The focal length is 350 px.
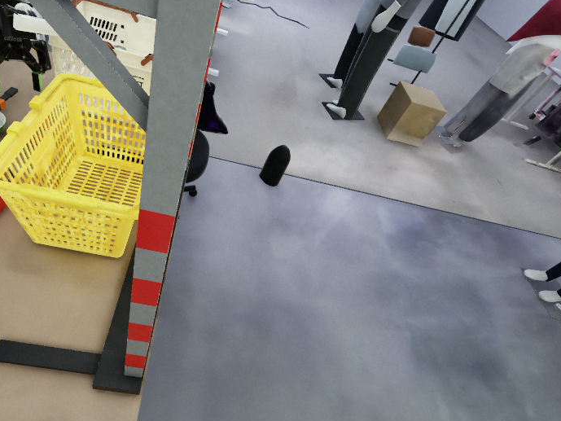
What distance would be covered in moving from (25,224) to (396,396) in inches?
67.55

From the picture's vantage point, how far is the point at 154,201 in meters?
0.252

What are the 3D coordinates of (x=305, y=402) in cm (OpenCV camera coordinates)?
(9.8, 83.3, 149.5)

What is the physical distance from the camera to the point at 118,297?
0.610m

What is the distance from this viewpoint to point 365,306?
78.51 inches

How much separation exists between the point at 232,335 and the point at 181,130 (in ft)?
4.955

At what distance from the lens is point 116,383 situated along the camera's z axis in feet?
1.639

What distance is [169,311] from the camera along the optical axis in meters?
1.533

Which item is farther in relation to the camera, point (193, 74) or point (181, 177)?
point (181, 177)

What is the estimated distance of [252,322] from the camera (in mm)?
1657

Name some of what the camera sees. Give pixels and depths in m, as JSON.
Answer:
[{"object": "yellow shopping basket", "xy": [62, 85], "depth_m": 0.687}]

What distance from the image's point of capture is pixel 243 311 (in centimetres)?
168.1

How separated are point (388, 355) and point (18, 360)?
5.652ft

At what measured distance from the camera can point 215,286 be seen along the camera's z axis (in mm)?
1716

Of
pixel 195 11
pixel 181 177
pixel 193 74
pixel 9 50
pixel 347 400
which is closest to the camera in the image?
pixel 195 11

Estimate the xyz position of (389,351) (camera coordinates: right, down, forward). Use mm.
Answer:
(540, 727, 1847)

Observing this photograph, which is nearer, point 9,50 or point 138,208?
point 138,208

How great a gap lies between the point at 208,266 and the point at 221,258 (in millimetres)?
95
